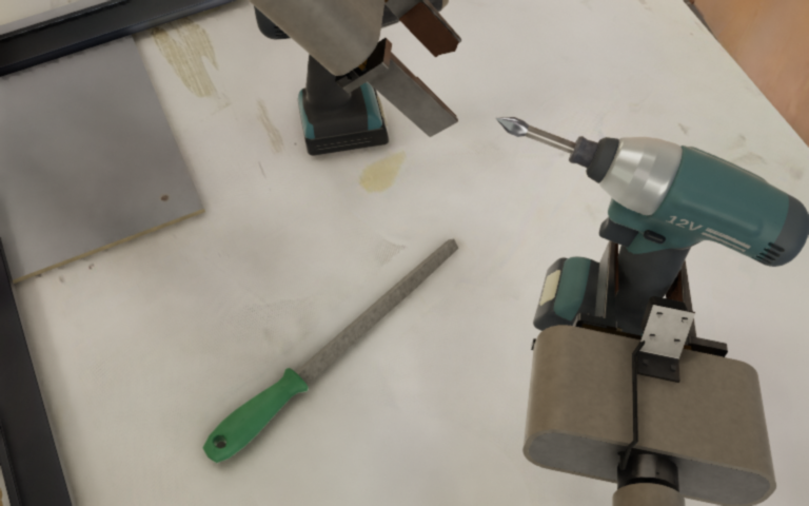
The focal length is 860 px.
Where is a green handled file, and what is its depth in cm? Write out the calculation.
Location: (245, 420)
Opposite edges: (207, 456), (449, 239)
Span in pixels = sqrt((449 - 207)^2 + (456 - 239)^2) = 325 px
Physical span: about 30.5 cm
Depth = focal length * physical span / span in pixels = 860 * 30.5 / 325 = 80.7 cm
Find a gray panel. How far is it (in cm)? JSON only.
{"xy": [100, 172], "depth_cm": 88.8}
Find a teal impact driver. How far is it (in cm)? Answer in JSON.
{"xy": [675, 194], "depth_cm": 53.6}
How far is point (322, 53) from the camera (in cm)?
56.0
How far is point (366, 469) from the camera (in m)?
0.740
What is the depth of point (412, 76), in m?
0.603
